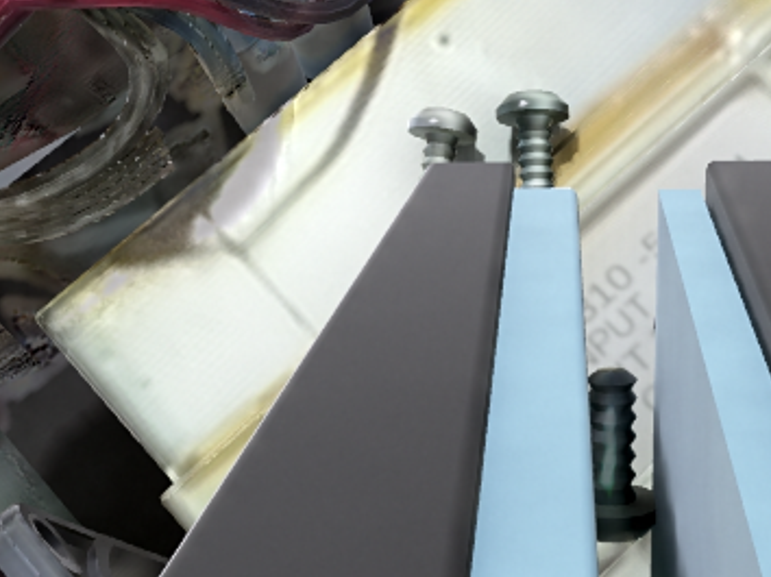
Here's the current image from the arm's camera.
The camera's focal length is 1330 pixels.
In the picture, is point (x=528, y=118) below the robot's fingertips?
Nope.
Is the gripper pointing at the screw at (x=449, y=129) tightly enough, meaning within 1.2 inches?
Yep.
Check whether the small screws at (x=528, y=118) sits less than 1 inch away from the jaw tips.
Nope.
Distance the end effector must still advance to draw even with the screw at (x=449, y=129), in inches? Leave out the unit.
1.3
